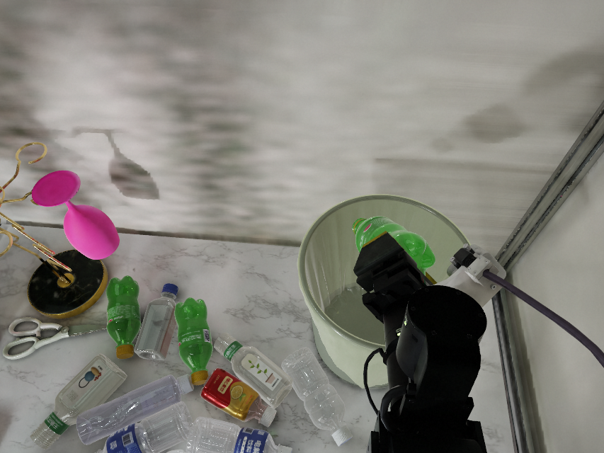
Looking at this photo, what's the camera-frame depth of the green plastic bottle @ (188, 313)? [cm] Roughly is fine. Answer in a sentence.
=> Looking through the camera, the green plastic bottle @ (188, 313) is about 83 cm away.
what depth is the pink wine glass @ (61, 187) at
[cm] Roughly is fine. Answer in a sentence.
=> In camera coordinates, the pink wine glass @ (61, 187) has a depth of 69 cm.
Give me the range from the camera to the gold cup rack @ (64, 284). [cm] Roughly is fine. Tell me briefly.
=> The gold cup rack @ (64, 284) sits 91 cm from the camera.
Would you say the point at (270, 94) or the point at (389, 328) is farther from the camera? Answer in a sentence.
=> Seen from the camera, of the point at (270, 94) and the point at (389, 328) the further one is the point at (270, 94).
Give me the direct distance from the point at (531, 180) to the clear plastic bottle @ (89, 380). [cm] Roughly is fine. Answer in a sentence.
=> Going straight from the point at (531, 180) to the clear plastic bottle @ (89, 380) covers 85 cm.
